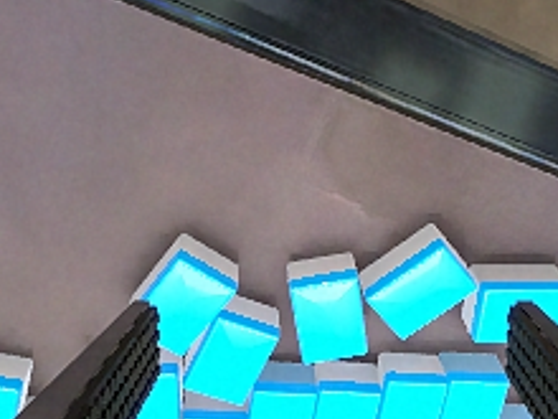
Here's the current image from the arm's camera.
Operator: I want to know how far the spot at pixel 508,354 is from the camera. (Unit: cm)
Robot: Close to 17.9 centimetres.
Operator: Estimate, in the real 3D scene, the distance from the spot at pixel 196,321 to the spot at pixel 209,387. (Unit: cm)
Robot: Approximately 4.4 centimetres.
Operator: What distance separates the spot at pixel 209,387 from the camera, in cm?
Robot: Roughly 37.9 centimetres.
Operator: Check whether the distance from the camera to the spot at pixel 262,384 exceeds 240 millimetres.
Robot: yes
